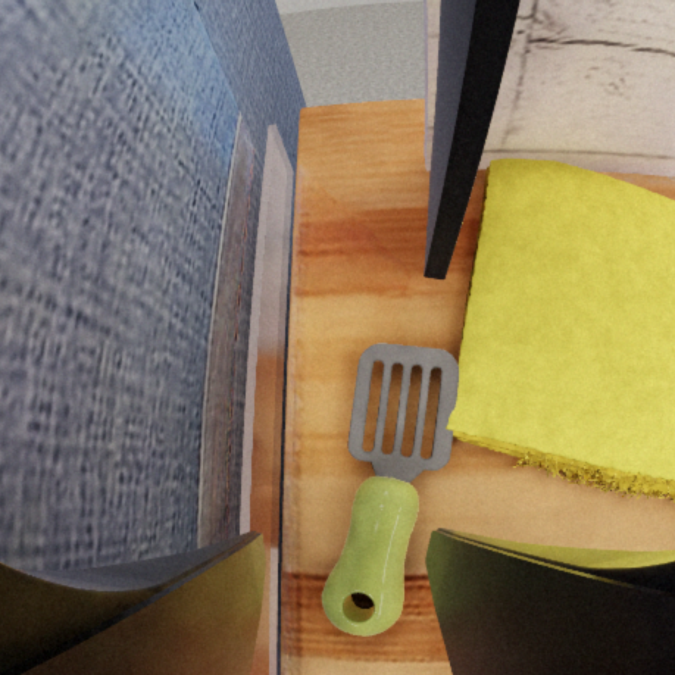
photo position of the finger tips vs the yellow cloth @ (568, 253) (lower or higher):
lower
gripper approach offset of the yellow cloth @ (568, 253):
2.8 in
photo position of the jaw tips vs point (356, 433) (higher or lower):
lower
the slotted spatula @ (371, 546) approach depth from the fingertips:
0.5 in
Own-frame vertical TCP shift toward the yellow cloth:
up
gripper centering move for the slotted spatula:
right by 0.3 in; down by 0.6 in
